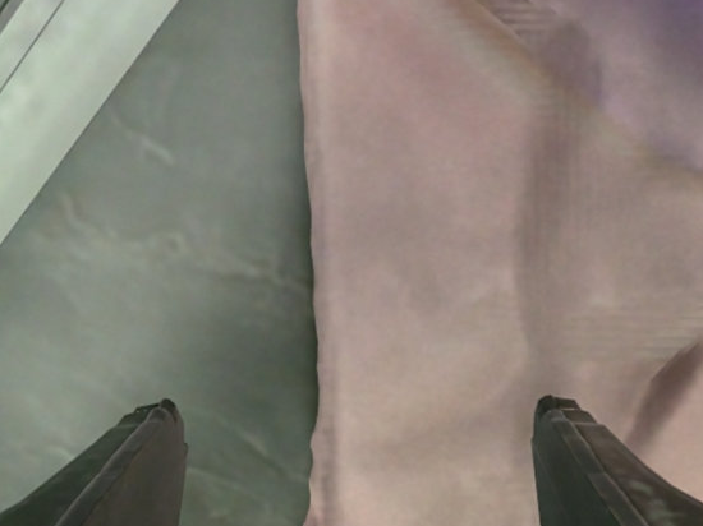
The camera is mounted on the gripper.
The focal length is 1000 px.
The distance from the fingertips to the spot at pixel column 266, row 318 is 6.4 cm.
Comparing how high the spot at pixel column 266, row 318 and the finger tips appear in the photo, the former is higher.
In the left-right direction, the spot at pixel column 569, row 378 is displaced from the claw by 4.0 cm to the right.
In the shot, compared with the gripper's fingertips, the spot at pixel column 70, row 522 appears lower.
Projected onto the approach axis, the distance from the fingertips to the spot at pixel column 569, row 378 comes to 3.6 cm.
